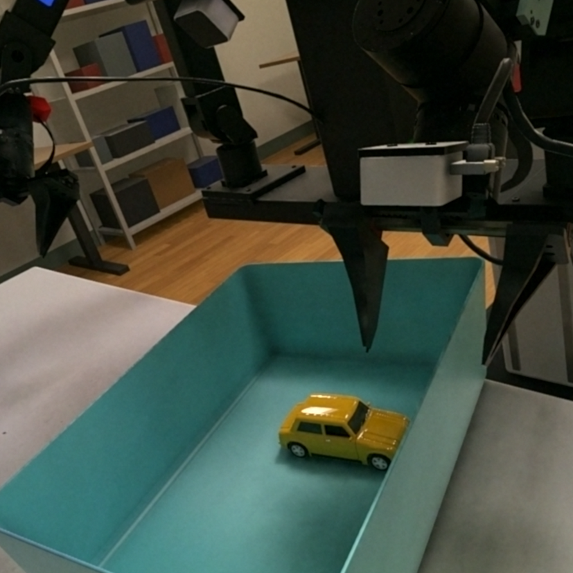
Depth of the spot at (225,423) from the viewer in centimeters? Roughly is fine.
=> Roughly 55 cm from the viewpoint.
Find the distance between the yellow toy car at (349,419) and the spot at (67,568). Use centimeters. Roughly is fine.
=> Around 22 cm.
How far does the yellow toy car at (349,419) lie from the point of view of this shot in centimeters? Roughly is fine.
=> The yellow toy car at (349,419) sits about 45 cm away.
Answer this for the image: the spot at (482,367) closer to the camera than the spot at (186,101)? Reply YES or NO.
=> YES.
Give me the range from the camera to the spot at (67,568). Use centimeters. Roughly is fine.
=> That's 32 cm.
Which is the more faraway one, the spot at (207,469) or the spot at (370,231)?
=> The spot at (207,469).
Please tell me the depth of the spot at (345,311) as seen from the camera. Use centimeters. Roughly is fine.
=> Estimated at 57 cm.
